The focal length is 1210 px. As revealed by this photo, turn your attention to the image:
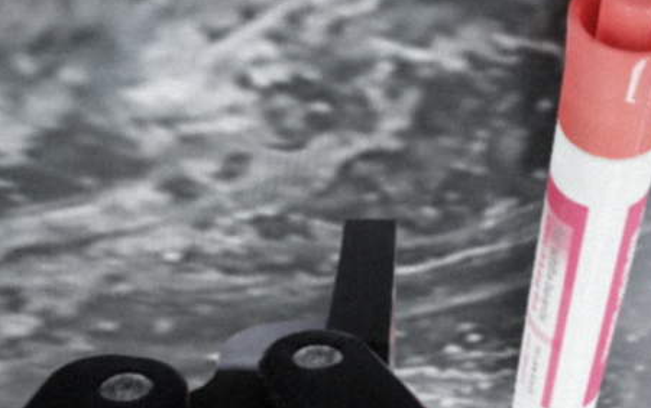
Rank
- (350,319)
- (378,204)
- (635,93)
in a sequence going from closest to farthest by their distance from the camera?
1. (350,319)
2. (635,93)
3. (378,204)

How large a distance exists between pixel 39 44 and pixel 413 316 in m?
0.094

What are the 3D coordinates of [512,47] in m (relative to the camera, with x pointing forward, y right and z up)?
(0.192, 0.030, 0.025)

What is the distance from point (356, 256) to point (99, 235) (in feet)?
0.319

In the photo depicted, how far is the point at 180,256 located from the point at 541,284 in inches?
2.81

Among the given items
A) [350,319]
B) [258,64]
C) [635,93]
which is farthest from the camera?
[258,64]

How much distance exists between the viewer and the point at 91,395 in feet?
0.380

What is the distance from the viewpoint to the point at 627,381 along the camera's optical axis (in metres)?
0.261

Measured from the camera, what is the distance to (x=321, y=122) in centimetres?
20.8

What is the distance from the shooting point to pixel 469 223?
0.739 ft

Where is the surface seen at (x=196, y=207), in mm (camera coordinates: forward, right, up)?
(228, -24, -1)

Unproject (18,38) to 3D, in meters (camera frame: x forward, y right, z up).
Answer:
(0.200, -0.050, 0.027)

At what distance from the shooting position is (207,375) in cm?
27.0

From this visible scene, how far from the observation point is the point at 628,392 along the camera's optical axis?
0.866ft

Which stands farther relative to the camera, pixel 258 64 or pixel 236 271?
pixel 236 271

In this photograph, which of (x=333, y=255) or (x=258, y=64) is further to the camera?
(x=333, y=255)

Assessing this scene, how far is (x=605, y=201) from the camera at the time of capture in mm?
192

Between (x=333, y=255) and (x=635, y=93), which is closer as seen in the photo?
(x=635, y=93)

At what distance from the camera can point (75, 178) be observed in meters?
0.224

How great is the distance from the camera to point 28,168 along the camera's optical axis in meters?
0.223

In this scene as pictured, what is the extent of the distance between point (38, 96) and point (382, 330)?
10.0cm
